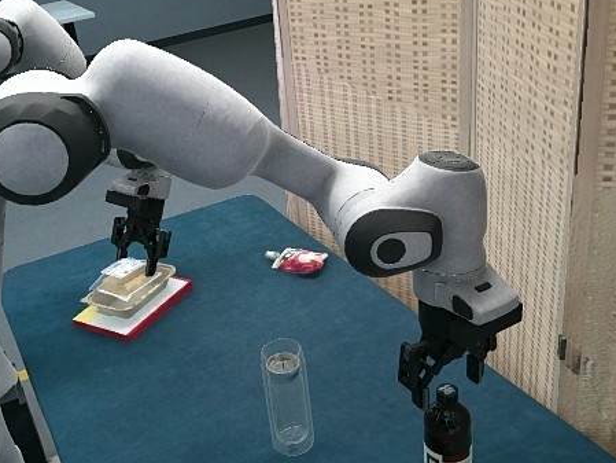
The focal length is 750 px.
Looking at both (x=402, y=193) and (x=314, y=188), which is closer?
(x=402, y=193)

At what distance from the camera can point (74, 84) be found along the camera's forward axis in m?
0.718

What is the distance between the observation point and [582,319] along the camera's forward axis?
115.1 centimetres

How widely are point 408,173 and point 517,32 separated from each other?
0.491 m

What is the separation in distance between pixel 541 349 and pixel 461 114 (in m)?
0.508

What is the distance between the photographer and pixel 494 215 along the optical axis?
1.459 m

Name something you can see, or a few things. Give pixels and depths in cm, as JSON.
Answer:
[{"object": "pink pouch", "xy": [310, 261], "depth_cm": 164.0}, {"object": "clear cylindrical container", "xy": [294, 407], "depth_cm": 113.3}]

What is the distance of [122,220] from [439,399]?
2.789ft

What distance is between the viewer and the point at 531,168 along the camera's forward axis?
4.023 ft

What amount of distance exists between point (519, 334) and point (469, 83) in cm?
49.6

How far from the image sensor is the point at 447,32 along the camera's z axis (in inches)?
58.36

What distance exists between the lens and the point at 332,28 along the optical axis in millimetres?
1661

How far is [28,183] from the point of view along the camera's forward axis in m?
0.650

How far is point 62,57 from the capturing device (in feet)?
4.050

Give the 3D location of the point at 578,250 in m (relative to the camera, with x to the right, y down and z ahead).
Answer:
(0.390, 0.028, 1.102)

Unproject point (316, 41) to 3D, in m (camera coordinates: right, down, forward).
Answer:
(0.019, -0.432, 1.709)

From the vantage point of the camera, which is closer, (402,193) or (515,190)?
(402,193)
